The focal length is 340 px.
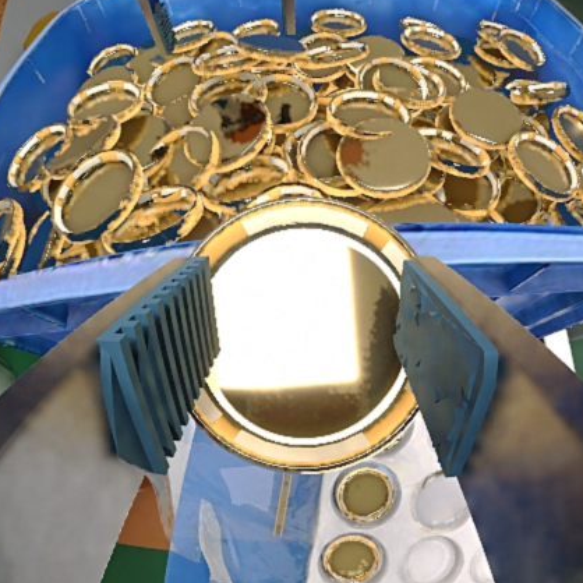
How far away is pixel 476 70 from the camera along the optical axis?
306 mm

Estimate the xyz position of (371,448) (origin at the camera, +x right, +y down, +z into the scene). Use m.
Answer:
(0.017, 0.034, 0.068)

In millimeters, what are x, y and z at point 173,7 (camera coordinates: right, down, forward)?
(-152, -352, 310)

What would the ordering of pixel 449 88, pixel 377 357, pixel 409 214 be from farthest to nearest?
pixel 449 88 → pixel 409 214 → pixel 377 357

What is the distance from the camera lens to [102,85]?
236 mm

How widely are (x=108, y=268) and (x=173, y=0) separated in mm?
399

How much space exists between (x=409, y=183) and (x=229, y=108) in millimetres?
139

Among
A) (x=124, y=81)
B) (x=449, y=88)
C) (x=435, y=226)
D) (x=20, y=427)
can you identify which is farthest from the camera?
(x=449, y=88)

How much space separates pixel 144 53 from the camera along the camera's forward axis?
305 millimetres

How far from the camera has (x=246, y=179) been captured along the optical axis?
0.797 feet

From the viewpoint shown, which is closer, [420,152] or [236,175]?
[420,152]

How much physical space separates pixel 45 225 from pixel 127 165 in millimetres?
85

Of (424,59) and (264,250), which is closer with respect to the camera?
(264,250)

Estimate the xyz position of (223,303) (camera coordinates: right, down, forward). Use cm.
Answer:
(-1.7, 0.3, 8.6)

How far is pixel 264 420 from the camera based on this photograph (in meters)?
0.08

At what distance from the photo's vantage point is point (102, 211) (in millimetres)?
184

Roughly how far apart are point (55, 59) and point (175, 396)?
0.43 m

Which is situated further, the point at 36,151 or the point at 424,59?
the point at 424,59

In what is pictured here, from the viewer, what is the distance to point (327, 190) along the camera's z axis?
0.772ft

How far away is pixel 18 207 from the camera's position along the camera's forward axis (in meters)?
0.18

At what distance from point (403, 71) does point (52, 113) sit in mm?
361

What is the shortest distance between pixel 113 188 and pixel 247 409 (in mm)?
174

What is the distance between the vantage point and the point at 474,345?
3.7cm
